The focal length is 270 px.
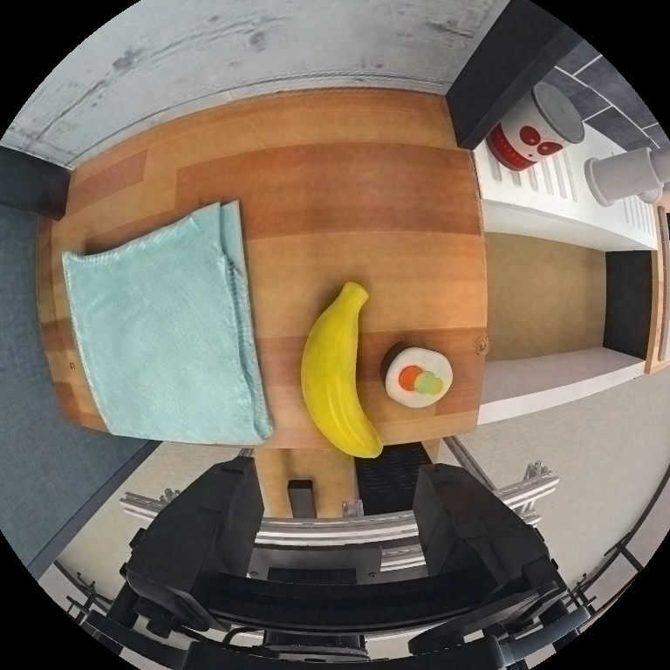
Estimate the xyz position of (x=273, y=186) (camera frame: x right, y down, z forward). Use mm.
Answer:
(-36, -88, 139)

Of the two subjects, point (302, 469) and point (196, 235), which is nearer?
point (196, 235)

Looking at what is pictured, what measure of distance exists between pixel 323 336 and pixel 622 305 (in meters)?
0.433

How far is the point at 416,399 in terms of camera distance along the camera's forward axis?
138mm

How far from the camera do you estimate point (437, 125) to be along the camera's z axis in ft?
0.429

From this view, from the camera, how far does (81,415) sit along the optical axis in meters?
0.166

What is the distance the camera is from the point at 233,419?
6.05 inches

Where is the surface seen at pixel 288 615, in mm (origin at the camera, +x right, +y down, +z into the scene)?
(-9, 52, 29)

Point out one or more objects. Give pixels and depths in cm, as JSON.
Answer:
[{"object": "light blue towel", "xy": [133, 302], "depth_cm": 13.8}, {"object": "yellow banana", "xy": [324, 366], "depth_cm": 13.0}]

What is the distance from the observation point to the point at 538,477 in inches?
7.96

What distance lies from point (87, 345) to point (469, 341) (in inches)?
10.83

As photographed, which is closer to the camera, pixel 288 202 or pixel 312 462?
pixel 288 202

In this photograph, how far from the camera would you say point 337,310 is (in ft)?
0.443

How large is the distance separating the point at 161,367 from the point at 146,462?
0.999 m

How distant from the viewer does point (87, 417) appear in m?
0.166

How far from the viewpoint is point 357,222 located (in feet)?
0.471

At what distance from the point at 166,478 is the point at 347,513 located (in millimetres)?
957

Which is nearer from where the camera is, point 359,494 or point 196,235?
point 196,235
